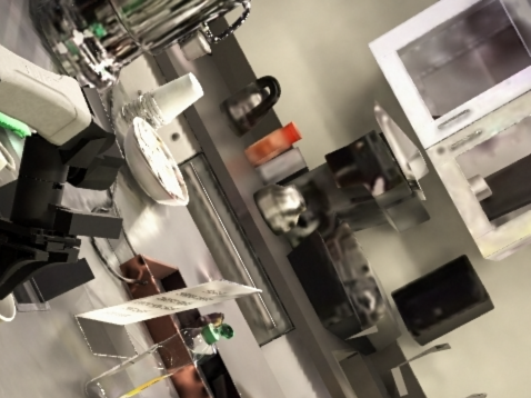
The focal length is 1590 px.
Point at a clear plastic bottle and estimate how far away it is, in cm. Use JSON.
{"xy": [120, 387], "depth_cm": 243.6}
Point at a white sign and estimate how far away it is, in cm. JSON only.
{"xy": [102, 339], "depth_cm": 263.8}
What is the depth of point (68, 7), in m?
3.256
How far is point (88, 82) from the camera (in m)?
3.271
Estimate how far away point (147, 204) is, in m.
3.294
